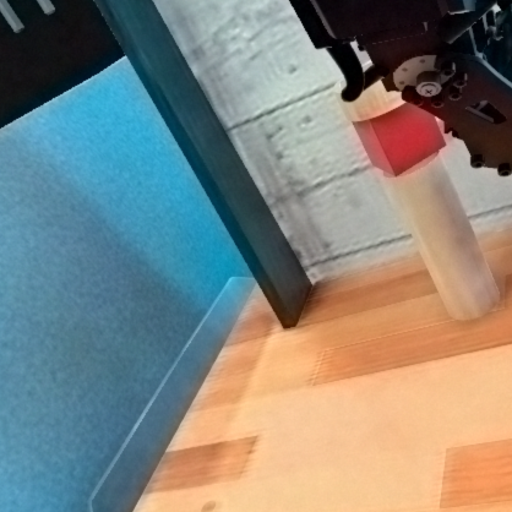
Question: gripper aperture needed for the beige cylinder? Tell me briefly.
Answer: It measures about 0.028 m.

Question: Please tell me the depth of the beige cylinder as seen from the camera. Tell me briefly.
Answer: The camera is 0.317 m from the beige cylinder.

